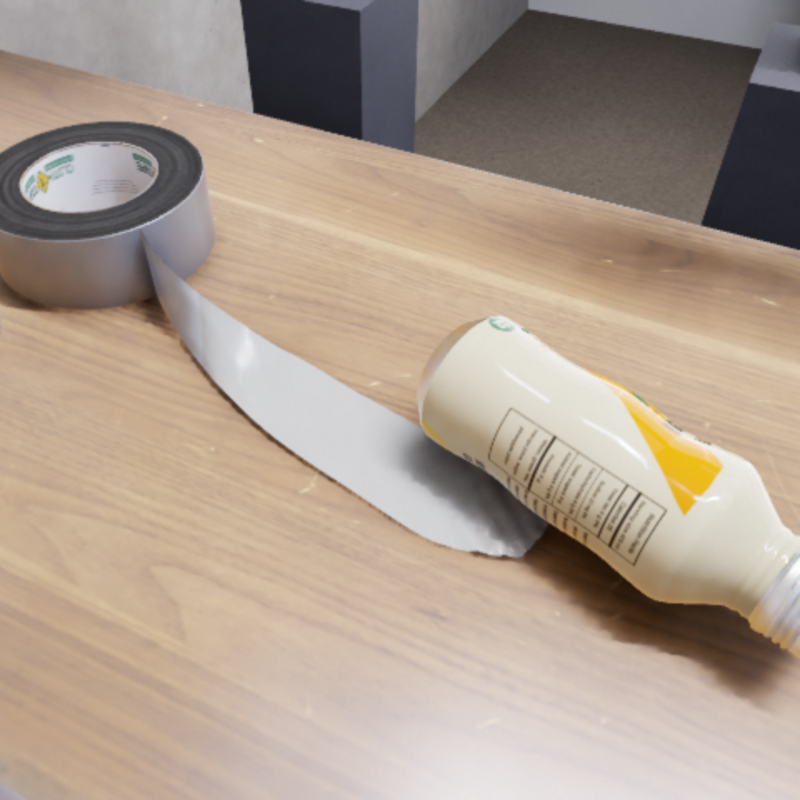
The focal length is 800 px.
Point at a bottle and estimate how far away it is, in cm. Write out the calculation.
Pixel: (735, 554)
Edges: (441, 342), (774, 585)
Apparent size = sqrt((774 - 441)^2 + (585 - 342)^2) = 412 px
Actual size ≈ 15.6 cm
Distance from the camera = focal length * actual size / apparent size = 800 * 15.6 / 412 = 30.3 cm
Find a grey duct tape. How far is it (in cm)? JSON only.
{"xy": [134, 204], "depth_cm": 45.4}
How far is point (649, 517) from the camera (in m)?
0.294
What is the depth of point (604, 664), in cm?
31.2
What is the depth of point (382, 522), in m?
0.360
